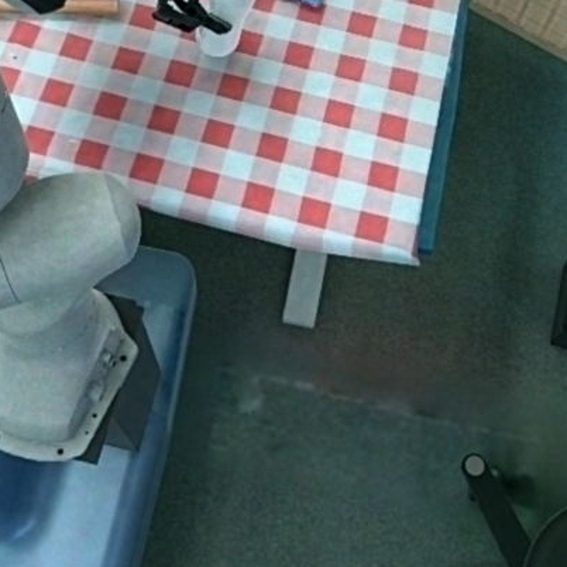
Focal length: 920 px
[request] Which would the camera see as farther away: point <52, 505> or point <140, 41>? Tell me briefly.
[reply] Looks like point <52, 505>.
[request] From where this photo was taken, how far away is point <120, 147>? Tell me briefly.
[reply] About 129 cm.
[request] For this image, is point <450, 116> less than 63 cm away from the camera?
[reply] No
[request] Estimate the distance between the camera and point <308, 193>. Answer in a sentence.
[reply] The depth is 128 cm.
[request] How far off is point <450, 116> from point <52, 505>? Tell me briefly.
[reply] roughly 90 cm
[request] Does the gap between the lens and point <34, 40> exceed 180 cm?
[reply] No
